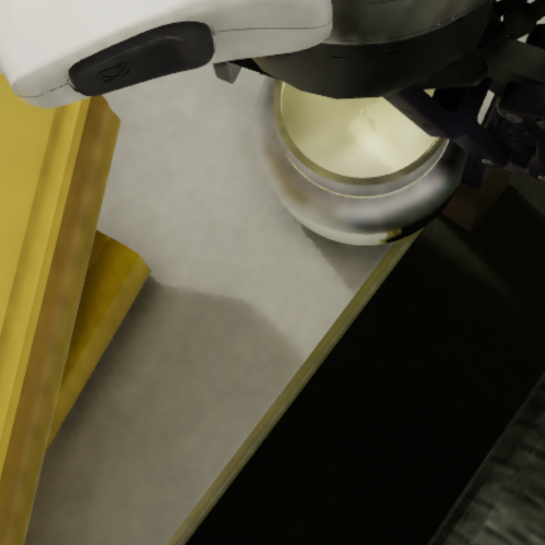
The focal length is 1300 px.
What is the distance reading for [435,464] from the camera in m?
0.90

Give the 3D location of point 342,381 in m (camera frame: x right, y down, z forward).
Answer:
(0.049, 0.077, 0.920)

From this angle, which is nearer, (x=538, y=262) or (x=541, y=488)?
(x=541, y=488)

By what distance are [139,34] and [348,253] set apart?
0.24m

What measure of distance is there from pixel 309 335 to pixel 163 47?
229mm

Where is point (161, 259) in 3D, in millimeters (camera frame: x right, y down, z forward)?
(-42, -5, 488)

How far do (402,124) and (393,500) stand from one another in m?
0.50

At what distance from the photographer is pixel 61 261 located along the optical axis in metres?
0.41

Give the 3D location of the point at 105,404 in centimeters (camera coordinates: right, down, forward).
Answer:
(-6.1, 4.8, 47.9)

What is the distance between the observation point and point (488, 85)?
1.254ft

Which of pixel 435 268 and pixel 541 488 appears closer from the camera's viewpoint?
pixel 541 488

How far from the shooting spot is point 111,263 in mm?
447

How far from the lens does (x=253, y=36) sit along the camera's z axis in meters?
0.26

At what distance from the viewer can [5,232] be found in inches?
15.91

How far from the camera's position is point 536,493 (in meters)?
0.50

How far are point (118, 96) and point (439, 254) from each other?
47.0cm

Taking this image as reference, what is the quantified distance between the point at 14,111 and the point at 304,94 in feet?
0.33

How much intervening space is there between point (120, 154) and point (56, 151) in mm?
89

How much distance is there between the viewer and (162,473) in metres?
0.47

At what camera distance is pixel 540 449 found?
0.51m
